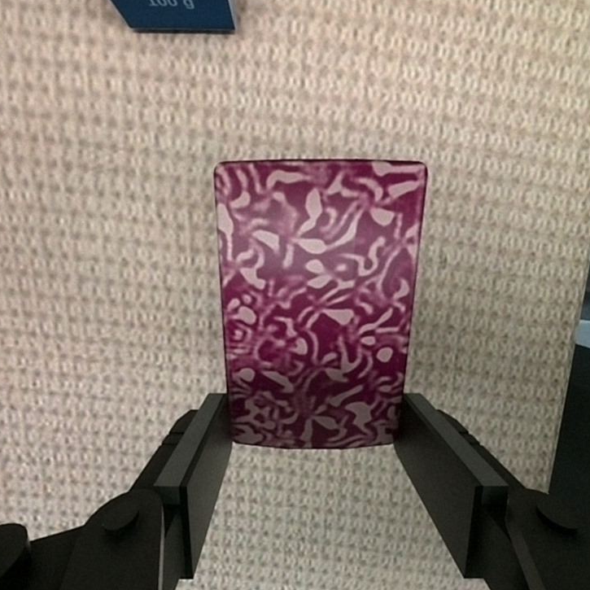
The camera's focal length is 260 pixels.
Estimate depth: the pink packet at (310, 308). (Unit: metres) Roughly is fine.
Somewhere near 0.07 m.
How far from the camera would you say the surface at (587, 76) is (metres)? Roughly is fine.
The depth is 0.13 m.
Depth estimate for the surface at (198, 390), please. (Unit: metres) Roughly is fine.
Roughly 0.15 m.
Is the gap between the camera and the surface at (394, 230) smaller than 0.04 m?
No.
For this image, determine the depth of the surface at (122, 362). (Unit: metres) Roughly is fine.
0.14 m or so.
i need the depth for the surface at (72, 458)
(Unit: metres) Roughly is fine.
Roughly 0.15 m from the viewpoint.
